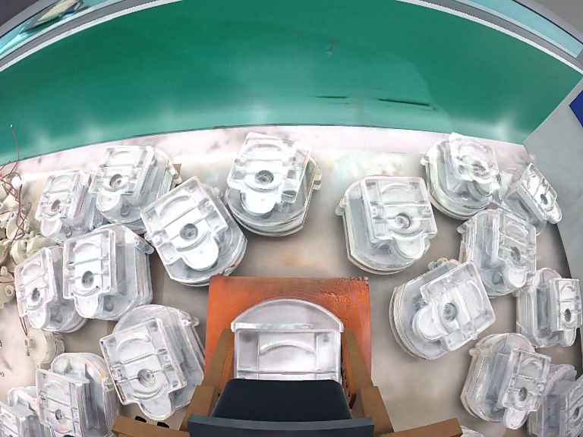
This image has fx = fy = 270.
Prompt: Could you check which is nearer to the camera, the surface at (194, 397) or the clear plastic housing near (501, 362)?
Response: the surface at (194, 397)

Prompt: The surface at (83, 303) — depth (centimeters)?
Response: 13.4 centimetres

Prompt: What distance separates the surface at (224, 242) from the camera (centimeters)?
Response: 17.8 centimetres

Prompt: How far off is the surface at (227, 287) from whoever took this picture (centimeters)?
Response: 16.2 centimetres

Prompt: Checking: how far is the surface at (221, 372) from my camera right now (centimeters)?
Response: 9.3 centimetres

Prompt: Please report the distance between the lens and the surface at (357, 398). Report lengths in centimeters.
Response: 8.3 centimetres

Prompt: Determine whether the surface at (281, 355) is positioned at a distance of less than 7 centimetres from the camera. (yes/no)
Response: no

